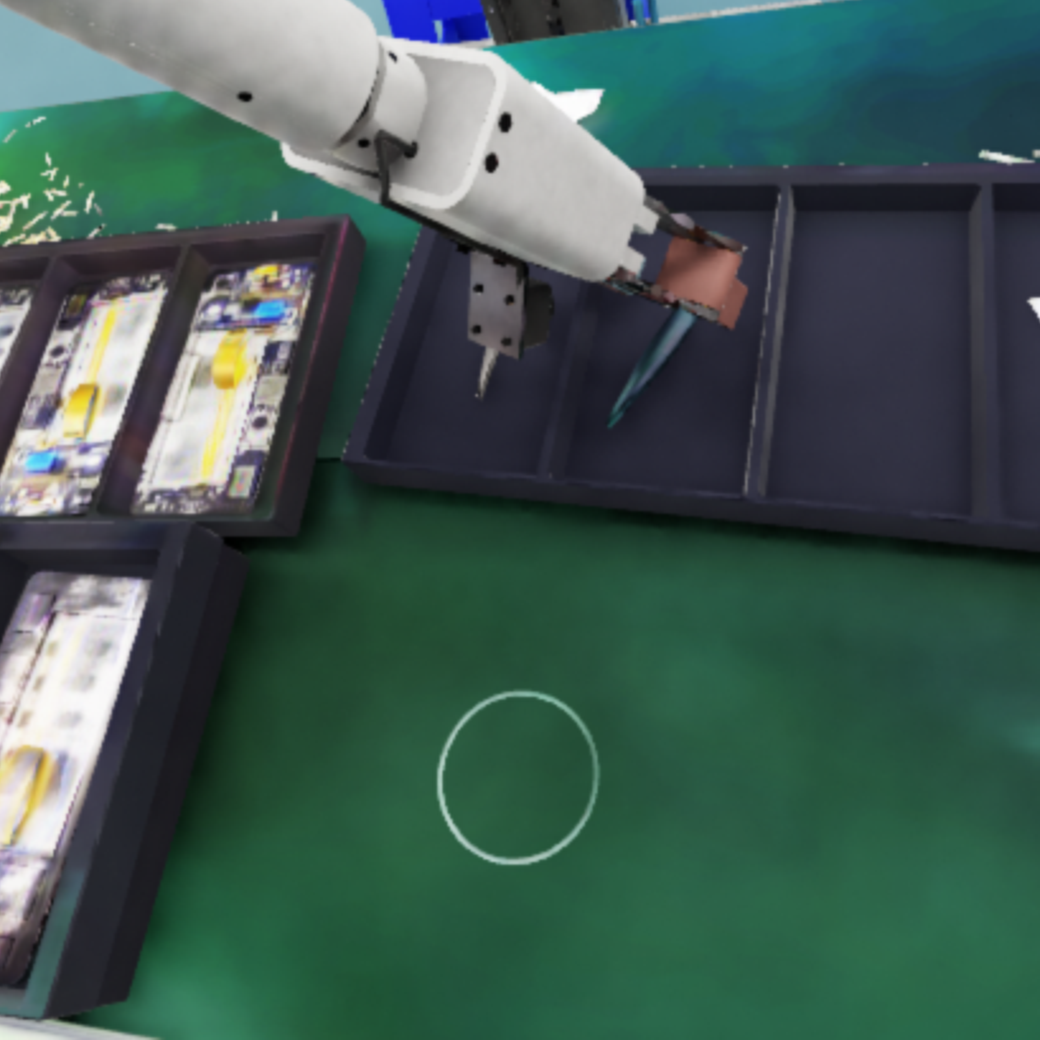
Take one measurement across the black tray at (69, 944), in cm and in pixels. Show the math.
Actual span ≈ 20.3 cm
Edges: (0, 524), (0, 1017)
Span in pixels = 1017 - 524 = 493 px
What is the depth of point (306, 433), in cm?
42.7
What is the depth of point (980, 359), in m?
0.36
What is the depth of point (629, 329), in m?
0.42
